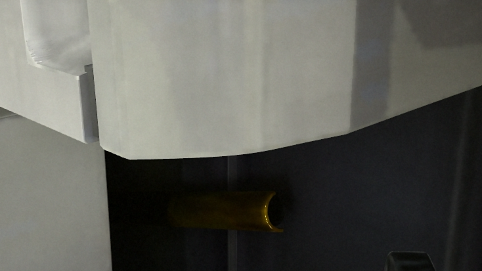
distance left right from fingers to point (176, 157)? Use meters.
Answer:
Maybe 0.005 m right.
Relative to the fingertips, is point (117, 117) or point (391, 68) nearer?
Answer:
Point (117, 117), it's closer.
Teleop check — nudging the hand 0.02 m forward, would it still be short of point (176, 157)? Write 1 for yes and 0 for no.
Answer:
1
